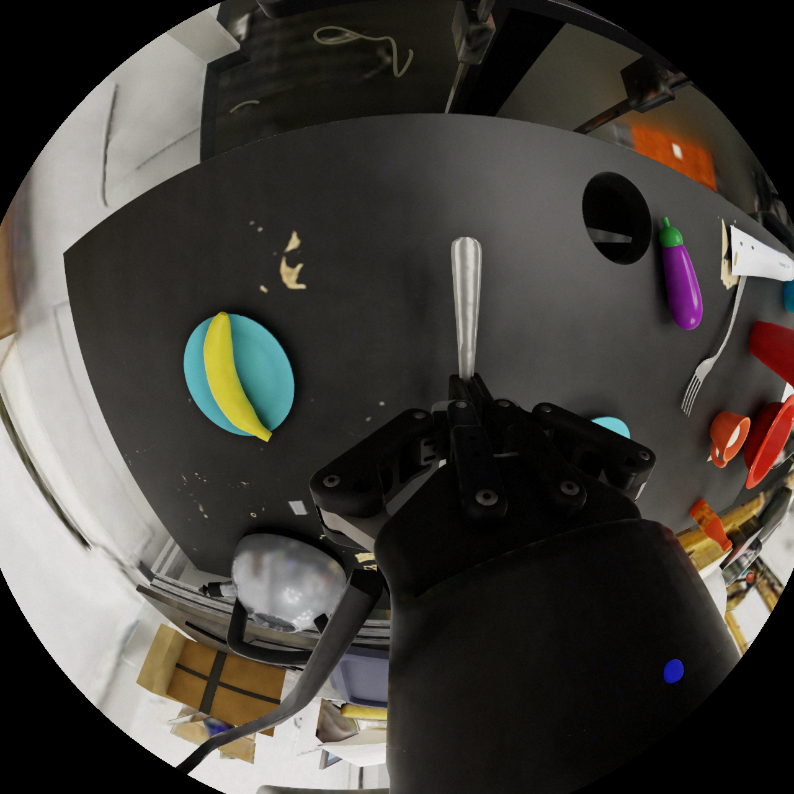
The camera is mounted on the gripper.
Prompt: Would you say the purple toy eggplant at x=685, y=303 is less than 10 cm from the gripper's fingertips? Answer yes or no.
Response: No

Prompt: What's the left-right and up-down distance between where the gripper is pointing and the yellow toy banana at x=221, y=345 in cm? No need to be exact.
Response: left 16, up 2

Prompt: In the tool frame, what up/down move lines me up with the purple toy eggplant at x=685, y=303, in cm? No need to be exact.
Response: up 7

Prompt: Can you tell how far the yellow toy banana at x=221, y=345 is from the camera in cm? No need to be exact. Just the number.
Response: 17

